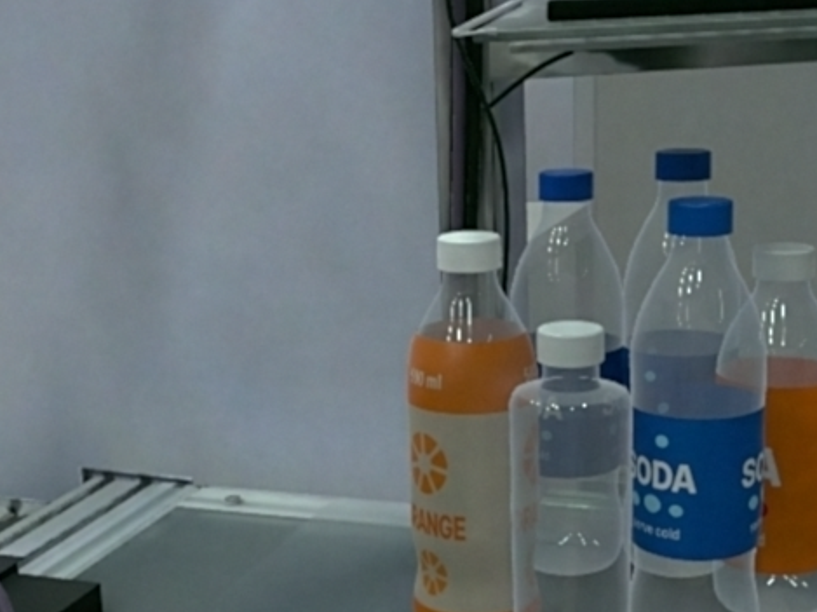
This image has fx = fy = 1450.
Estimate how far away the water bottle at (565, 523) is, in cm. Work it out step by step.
Actual size ≈ 5.5 cm
Opposite edges: (512, 523), (632, 523)
Apparent size = 632 - 512 = 120 px
Distance from the camera = focal length * actual size / apparent size = 1450 * 5.5 / 120 = 66.5 cm
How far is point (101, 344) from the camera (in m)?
1.010
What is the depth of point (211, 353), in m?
0.984
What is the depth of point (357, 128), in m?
0.909
